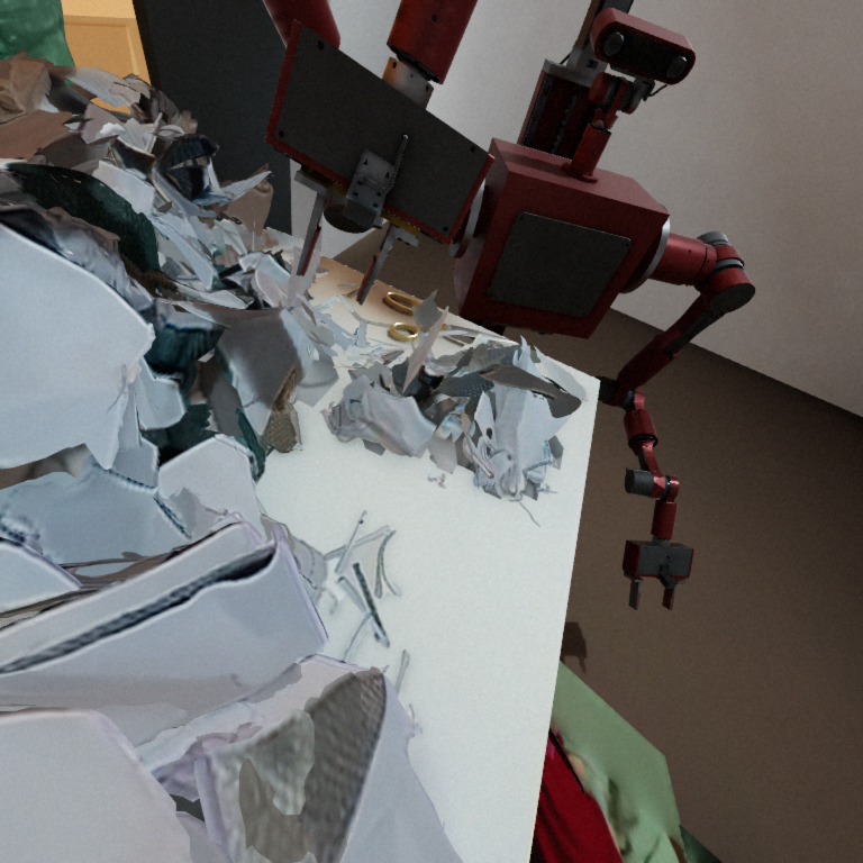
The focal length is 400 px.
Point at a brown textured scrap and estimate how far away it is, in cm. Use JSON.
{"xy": [283, 432], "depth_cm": 42.3}
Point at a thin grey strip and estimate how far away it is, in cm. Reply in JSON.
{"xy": [391, 532], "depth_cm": 38.8}
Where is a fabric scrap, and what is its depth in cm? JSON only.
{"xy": [217, 299], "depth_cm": 43.9}
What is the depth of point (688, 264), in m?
0.815
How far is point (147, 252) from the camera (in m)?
0.373
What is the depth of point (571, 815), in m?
0.867
